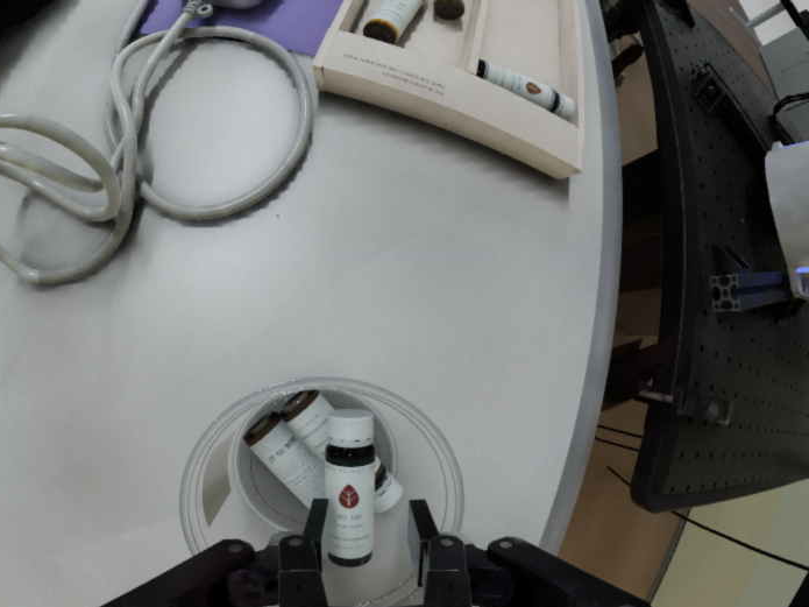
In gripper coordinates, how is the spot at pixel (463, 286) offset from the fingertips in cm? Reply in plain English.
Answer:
5.9 cm to the right, 11.0 cm up and 7.3 cm forward, relative to the hand.
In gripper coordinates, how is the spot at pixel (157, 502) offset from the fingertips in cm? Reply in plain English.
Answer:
12.7 cm to the left, 2.2 cm down and 4.3 cm forward, relative to the hand.
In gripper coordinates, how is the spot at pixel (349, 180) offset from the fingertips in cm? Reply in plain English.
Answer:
1.0 cm to the left, 17.2 cm up and 6.1 cm forward, relative to the hand.
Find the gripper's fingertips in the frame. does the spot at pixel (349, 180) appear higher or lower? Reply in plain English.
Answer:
The spot at pixel (349, 180) is higher in the frame.
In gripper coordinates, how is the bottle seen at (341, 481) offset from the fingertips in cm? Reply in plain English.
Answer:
1.2 cm to the left, 1.4 cm up and 1.1 cm forward, relative to the hand.
